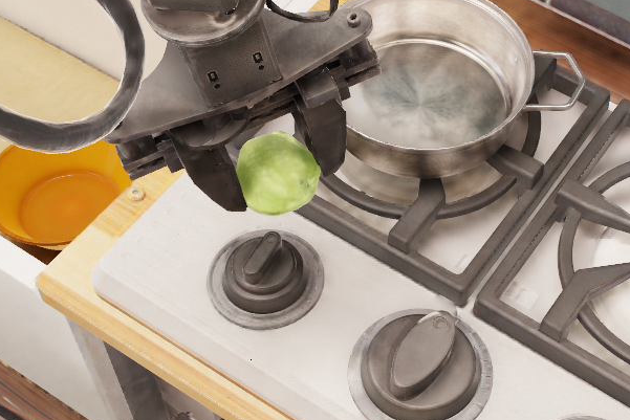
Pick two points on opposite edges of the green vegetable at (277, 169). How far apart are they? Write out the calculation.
Physical span ≈ 3.1 cm
Edge pixels: (267, 134), (290, 211)
Span in pixels = sqrt((290 - 267)^2 + (211 - 134)^2) = 80 px
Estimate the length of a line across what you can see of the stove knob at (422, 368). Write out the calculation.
Physical span ≈ 4.7 cm
Edge pixels: (363, 388), (474, 351)
Span in pixels = sqrt((474 - 363)^2 + (388 - 351)^2) = 117 px
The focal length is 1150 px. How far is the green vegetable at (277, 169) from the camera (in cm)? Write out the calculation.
Depth = focal length * physical span / span in pixels = 1150 * 3.1 / 80 = 44.6 cm
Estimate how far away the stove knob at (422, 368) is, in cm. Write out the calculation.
Depth = focal length * physical span / span in pixels = 1150 * 4.7 / 117 = 46.2 cm
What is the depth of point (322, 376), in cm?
46.6
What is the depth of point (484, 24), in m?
0.532
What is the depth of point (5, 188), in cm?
61.3
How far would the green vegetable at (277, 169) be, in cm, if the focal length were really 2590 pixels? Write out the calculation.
Depth = focal length * physical span / span in pixels = 2590 * 3.1 / 80 = 100.4 cm
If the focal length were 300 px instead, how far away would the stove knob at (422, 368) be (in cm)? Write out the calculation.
Depth = focal length * physical span / span in pixels = 300 * 4.7 / 117 = 12.1 cm
